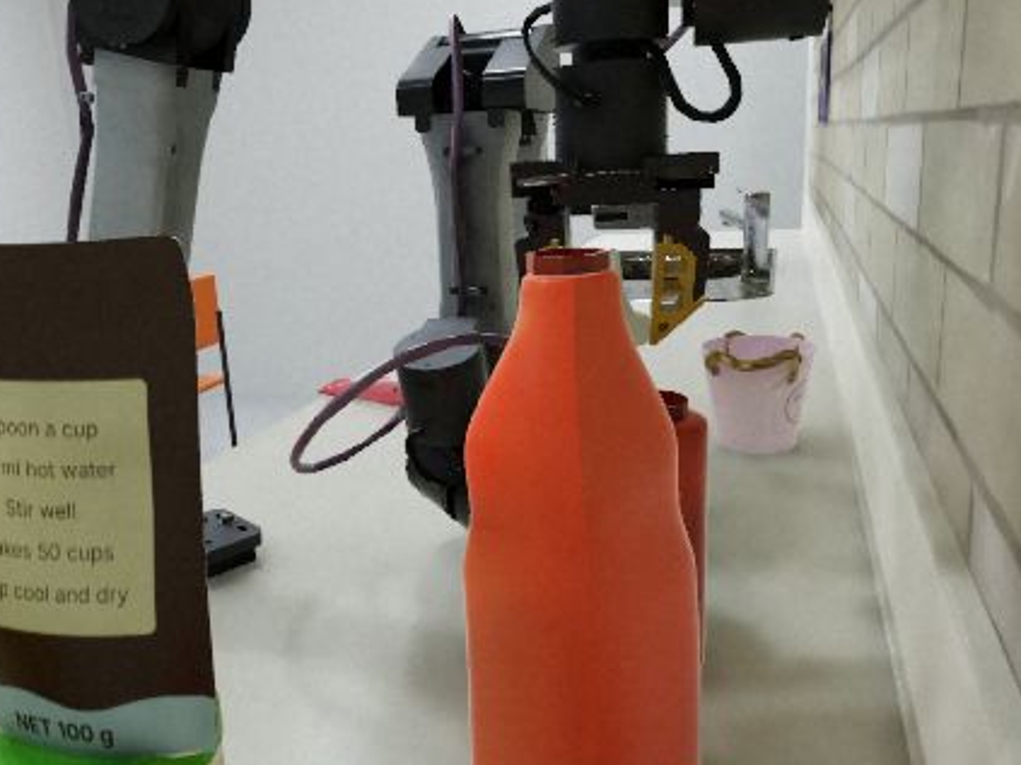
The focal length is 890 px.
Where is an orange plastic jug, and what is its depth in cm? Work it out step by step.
Pixel: (614, 640)
Opposite edges: (470, 524), (682, 524)
Span in pixels = 682 - 470 = 212 px
Physical span ≈ 8.3 cm
Distance from the camera = focal length * physical span / span in pixels = 890 * 8.3 / 212 = 34.8 cm
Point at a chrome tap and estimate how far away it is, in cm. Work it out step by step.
Pixel: (754, 259)
Opposite edges: (744, 188), (744, 281)
Span in pixels = 281 - 188 = 93 px
Physical span ≈ 18.8 cm
Distance from the camera = focal length * physical span / span in pixels = 890 * 18.8 / 93 = 179.9 cm
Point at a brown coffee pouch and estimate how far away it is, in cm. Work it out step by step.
Pixel: (25, 438)
Opposite edges: (39, 244), (66, 754)
Span in pixels = sqrt((66 - 39)^2 + (754 - 244)^2) = 511 px
Physical span ≈ 17.6 cm
Distance from the camera = focal length * physical span / span in pixels = 890 * 17.6 / 511 = 30.7 cm
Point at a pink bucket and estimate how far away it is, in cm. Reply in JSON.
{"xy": [744, 406], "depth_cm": 79.3}
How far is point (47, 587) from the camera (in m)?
0.299
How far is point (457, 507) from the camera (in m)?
0.568
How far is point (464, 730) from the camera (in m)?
0.446
